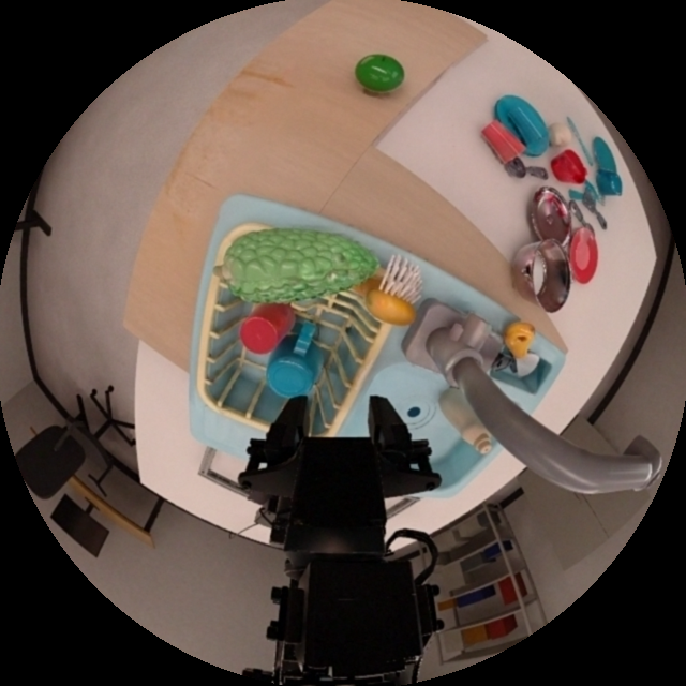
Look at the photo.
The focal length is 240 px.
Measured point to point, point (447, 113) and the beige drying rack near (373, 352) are 32.7 centimetres apart.
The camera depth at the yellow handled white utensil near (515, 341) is 16.9 centimetres.
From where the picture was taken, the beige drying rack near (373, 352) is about 18.3 centimetres away.
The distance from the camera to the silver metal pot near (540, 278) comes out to 27.0 centimetres.
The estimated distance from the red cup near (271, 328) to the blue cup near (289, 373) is 5.0 centimetres.
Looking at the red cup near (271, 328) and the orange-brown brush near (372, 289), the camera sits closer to the orange-brown brush.
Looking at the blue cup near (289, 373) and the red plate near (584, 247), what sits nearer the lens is the blue cup.
